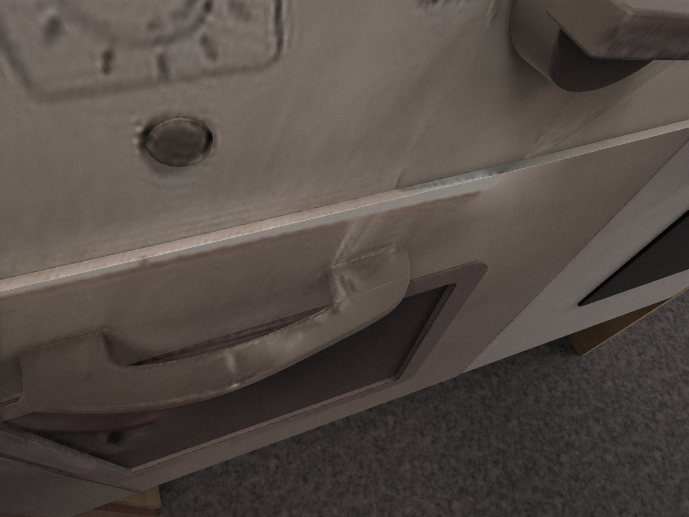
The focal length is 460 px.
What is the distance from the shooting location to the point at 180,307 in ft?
0.465

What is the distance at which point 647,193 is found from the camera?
210mm

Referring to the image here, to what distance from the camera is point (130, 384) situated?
12.9 centimetres

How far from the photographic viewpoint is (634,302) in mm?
447

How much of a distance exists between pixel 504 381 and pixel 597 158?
0.549m

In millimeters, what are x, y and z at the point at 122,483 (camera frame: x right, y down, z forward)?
(-151, 154, 313)

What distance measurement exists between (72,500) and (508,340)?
33.9 cm

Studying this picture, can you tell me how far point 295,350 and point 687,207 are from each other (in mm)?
236

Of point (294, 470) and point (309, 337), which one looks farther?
point (294, 470)

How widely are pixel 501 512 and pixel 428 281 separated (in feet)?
1.636

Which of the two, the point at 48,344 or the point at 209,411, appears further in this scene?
the point at 209,411

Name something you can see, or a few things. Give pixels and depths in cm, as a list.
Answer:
- toy oven door (96, 410): 12.5 cm

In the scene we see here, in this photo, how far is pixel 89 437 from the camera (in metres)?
0.220

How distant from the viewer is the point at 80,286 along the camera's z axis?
116 millimetres

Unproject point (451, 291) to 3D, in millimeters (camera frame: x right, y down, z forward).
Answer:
(50, 15, 216)

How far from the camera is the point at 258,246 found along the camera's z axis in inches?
5.07

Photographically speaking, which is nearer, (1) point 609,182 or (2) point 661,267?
(1) point 609,182

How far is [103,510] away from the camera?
0.389m
